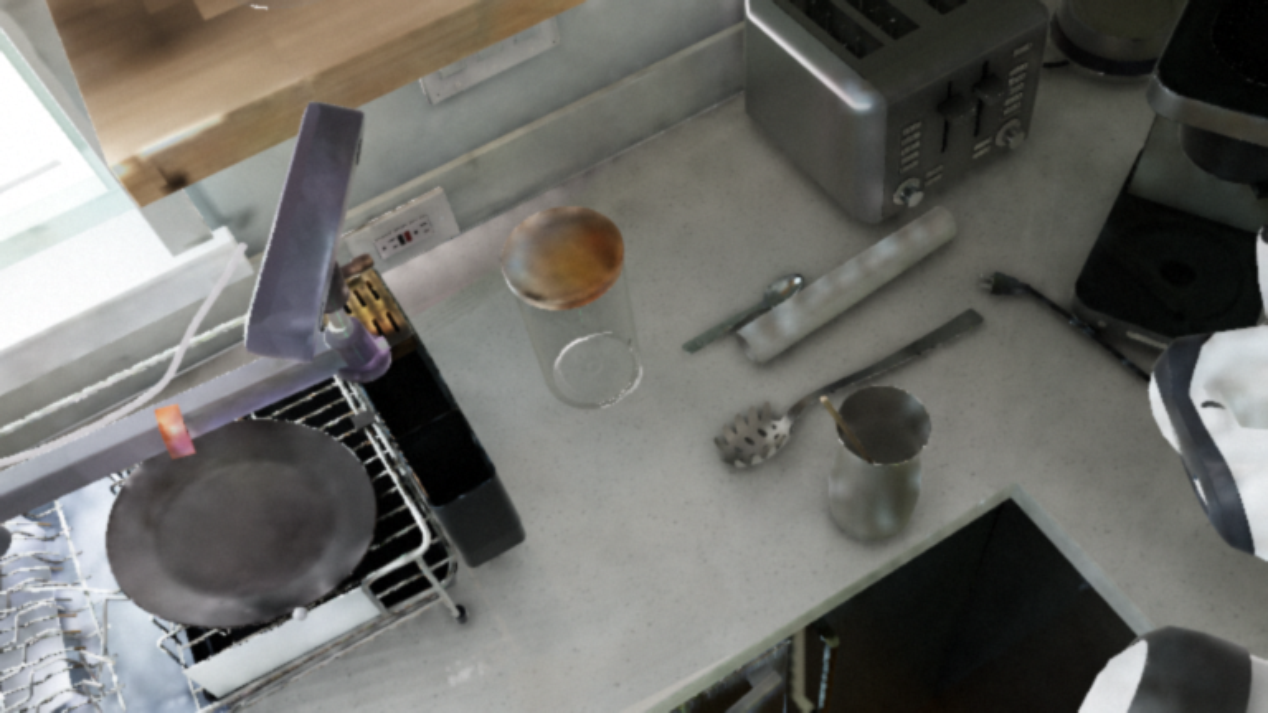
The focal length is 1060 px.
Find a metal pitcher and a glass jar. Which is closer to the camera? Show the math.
Metal pitcher: pixel (882, 489), depth ≈ 94.2 cm
Glass jar: pixel (598, 367), depth ≈ 108.2 cm
Comparison: 94.2 < 108.2
Closer: metal pitcher
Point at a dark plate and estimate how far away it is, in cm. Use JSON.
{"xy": [288, 509], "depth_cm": 97.0}
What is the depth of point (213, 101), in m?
0.686
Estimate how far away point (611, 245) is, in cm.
100.8
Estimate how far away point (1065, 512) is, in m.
1.020
